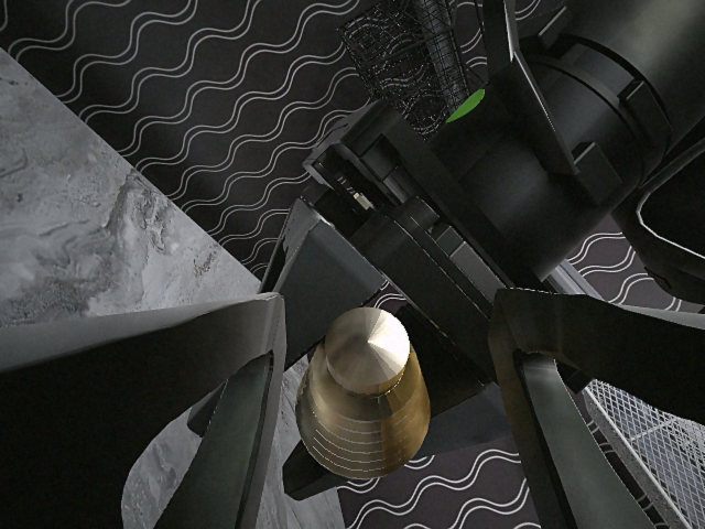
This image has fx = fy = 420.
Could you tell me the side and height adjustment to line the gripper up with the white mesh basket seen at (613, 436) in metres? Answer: 0.236 to the right, 0.245 down
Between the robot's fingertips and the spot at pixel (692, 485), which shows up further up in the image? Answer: the robot's fingertips
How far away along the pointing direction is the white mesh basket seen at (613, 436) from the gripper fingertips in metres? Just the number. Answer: 0.229
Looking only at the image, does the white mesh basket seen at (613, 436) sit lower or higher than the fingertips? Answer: lower
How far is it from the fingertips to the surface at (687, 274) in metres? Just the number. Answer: 0.138
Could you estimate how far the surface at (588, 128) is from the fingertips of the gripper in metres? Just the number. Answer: 0.074
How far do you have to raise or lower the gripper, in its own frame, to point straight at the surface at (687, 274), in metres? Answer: 0.016 down
